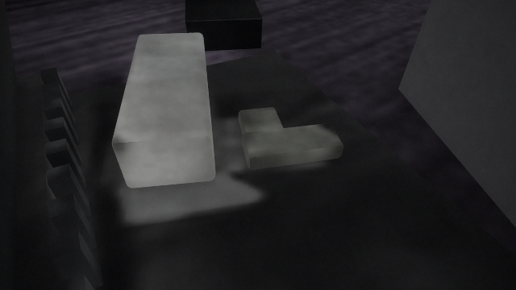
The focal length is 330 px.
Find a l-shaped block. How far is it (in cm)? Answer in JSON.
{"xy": [312, 147], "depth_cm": 18.3}
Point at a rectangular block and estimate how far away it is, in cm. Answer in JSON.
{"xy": [169, 90], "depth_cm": 18.1}
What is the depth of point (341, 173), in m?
0.18
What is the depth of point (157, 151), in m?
0.15
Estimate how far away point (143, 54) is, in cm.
21.1
